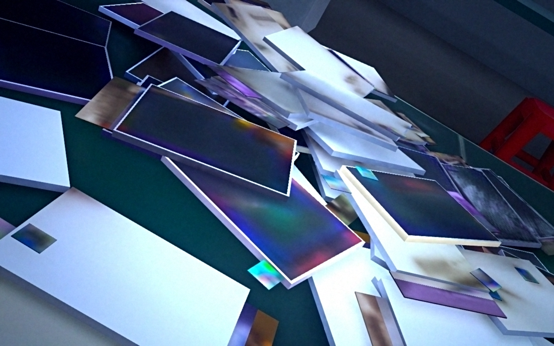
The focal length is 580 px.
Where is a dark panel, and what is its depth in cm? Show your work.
Position in the image: (257, 145)
Opposite edges: (94, 96), (293, 171)
Apparent size = sqrt((293 - 94)^2 + (171 - 96)^2) = 213 px
Real size: about 7.7 cm
Distance from the camera = focal length * real size / apparent size = 580 * 7.7 / 213 = 21.0 cm
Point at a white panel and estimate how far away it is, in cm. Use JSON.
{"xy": [148, 309], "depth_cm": 14.9}
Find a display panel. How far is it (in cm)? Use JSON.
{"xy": [417, 265], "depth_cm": 20.1}
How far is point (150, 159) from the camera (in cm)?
21.4
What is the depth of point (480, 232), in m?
0.248
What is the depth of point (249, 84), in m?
0.252
